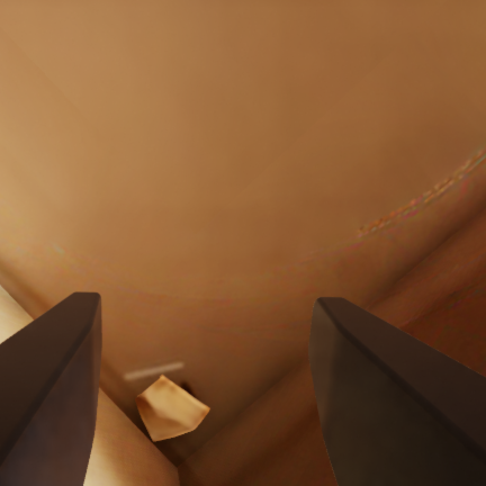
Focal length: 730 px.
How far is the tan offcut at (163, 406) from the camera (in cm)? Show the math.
Real size ≈ 1.8 cm
Opposite edges: (146, 389), (188, 431)
Apparent size = √((188 - 146)² + (431 - 389)²) = 59 px
Depth = focal length · real size / apparent size = 730 · 1.8 / 59 = 22.3 cm
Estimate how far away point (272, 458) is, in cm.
18.8
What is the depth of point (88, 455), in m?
0.10
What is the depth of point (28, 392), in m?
0.07
